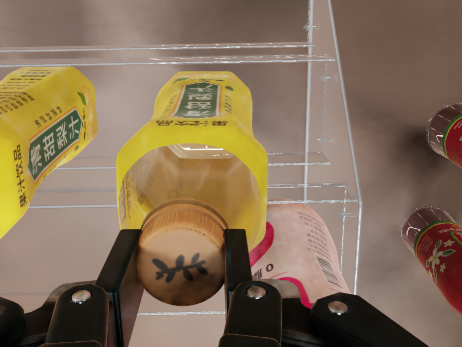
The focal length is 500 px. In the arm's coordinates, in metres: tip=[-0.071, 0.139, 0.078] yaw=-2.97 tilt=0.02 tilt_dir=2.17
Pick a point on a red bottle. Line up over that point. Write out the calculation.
Red bottle: pixel (451, 256)
Spot straight below the gripper: (184, 253)
Gap right in the picture: about 0.195 m
Gap up in the picture: about -0.114 m
Picture right, in the arm's axes = (cos(yaw), sin(yaw)) = (cos(-2.97), sin(-2.97)) = (-0.985, -0.171)
Picture up, in the arm's axes = (-sin(yaw), cos(yaw)) = (0.171, -0.985)
Move = gap right * picture right + gap up * picture up = 0.195 * (-0.985, -0.171) + (-0.114) * (0.171, -0.985) = (-0.212, 0.079) m
New position = tip + move = (-0.071, 0.139) + (-0.212, 0.079) = (-0.283, 0.218) m
Length of the move = sqrt((-0.212)^2 + 0.079^2) = 0.226 m
Lined up before the move (within 0.02 m)? 0.226 >= 0.02, so no
